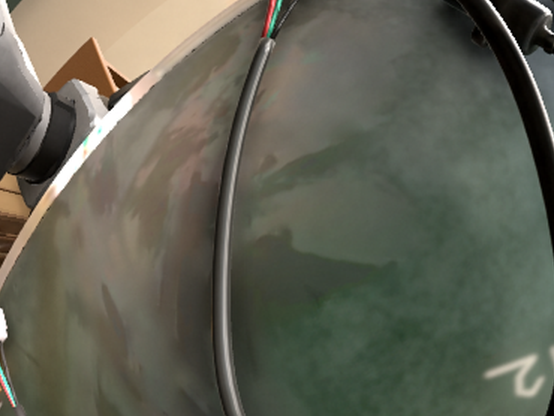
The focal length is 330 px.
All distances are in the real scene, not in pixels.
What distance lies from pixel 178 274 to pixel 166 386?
1.87 inches

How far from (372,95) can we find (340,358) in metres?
0.098

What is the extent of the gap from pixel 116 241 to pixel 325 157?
0.097 meters

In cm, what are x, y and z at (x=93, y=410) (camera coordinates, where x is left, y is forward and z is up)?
(9.5, 12.6, -9.5)

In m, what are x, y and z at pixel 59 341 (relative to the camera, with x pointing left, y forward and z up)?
(0.116, 0.138, -0.064)

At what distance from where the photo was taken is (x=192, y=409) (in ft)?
0.372

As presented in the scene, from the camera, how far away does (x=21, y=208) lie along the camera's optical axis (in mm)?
741

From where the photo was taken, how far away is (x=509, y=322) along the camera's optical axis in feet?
0.297

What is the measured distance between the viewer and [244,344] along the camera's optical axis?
0.113 m

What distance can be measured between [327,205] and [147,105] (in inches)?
3.90

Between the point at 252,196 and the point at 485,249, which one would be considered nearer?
the point at 485,249

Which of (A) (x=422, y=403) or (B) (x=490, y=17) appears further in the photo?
(A) (x=422, y=403)

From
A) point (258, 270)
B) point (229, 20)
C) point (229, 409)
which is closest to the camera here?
point (229, 409)

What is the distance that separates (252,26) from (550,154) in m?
0.133

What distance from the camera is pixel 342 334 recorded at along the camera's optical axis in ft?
0.346

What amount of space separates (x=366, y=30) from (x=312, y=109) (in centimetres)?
4.6

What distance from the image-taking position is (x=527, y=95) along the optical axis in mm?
64

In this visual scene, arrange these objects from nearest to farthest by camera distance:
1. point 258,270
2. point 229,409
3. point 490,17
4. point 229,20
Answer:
point 490,17
point 229,409
point 258,270
point 229,20

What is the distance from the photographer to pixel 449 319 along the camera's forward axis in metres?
0.097

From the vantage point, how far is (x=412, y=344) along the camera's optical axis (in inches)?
3.88

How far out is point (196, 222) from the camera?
12.8cm

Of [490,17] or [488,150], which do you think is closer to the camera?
[490,17]

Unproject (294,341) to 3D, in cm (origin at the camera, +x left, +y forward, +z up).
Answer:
(-0.6, 10.9, -4.7)
